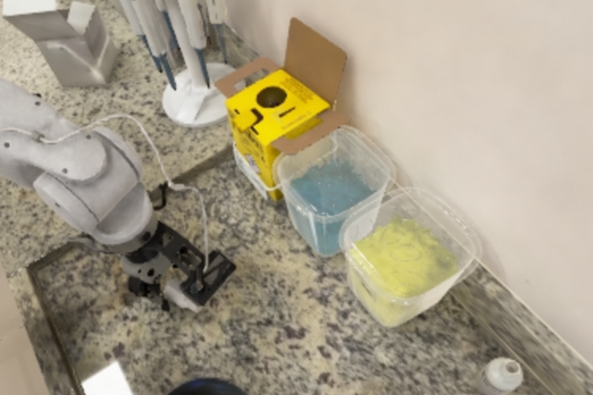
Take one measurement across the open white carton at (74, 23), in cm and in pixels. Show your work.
Real size ≈ 14.4 cm
Opposite edges: (41, 52), (96, 5)
Size in pixels = √((96 - 41)² + (52 - 5)²) = 72 px
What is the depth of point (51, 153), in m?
0.458
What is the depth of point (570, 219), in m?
0.437
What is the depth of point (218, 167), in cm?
85.2
